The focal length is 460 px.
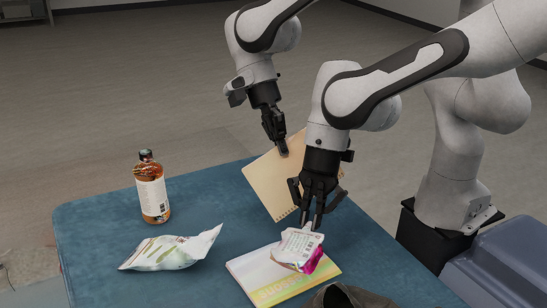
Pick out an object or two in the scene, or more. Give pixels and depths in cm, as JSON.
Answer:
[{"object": "tea bottle", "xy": [143, 174], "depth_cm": 104.1}, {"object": "white snack bag", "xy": [168, 253], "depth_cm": 95.6}]

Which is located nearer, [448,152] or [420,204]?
[448,152]

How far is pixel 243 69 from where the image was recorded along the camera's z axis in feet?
3.467

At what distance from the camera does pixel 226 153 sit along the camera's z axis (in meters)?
2.896

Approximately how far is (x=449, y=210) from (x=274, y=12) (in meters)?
0.630

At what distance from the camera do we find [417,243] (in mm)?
1192

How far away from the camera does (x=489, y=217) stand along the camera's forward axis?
1171 mm

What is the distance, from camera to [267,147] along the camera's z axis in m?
2.977

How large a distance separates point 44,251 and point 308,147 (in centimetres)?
167.3

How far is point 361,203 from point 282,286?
1.593 m

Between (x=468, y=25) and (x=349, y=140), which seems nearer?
(x=468, y=25)

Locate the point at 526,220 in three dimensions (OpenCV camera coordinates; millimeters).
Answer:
(629, 164, 1136)

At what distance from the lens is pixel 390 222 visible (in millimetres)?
2346

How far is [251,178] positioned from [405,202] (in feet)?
1.434

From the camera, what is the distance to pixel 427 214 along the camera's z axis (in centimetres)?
114.6

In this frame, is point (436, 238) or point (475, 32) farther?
point (436, 238)

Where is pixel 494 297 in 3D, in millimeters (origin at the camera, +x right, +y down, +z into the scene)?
(498, 323, 1033)

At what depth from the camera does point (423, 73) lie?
0.714 metres
